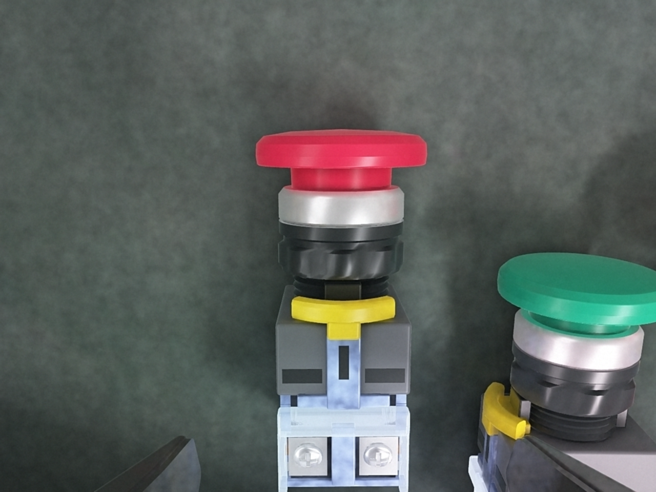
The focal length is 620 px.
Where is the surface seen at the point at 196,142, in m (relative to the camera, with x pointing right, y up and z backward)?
(-0.035, 0.027, -0.163)

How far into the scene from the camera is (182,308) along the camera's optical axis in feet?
0.560

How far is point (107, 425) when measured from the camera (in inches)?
6.94

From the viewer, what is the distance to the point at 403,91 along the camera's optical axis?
16.2 cm

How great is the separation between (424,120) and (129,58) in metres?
0.078

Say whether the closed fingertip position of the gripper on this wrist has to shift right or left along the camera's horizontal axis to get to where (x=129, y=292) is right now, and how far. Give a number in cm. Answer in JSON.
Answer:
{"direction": "left", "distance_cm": 5.9}

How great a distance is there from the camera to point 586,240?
0.169m

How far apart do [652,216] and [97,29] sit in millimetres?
154

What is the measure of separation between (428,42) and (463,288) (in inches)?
2.59

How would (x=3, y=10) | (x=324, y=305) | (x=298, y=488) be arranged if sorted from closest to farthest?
(x=324, y=305) < (x=3, y=10) < (x=298, y=488)

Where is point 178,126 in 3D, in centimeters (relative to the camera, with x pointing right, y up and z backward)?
(-3.9, 3.1, -16.2)

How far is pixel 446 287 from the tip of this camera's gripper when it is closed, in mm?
72

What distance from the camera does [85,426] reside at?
0.176 meters

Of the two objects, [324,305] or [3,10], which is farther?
[3,10]

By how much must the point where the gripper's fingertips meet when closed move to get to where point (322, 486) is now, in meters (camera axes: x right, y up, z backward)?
(-0.006, -0.018, -0.031)

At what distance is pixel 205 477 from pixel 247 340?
0.043 metres

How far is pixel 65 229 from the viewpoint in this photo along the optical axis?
0.547ft

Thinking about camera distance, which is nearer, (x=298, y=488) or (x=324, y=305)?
(x=324, y=305)

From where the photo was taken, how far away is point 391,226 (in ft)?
0.447

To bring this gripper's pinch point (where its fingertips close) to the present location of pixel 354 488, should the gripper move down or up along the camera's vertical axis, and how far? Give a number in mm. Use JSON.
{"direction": "down", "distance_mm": 34}

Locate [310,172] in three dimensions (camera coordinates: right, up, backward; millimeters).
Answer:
(-4, 16, -135)

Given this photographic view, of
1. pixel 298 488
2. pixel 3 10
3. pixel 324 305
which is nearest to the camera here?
pixel 324 305

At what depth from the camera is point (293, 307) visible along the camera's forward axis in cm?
13.2

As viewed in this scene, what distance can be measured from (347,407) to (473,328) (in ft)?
0.178

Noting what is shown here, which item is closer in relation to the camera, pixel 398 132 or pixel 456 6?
pixel 398 132

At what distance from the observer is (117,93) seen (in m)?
0.161

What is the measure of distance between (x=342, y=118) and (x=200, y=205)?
0.146ft
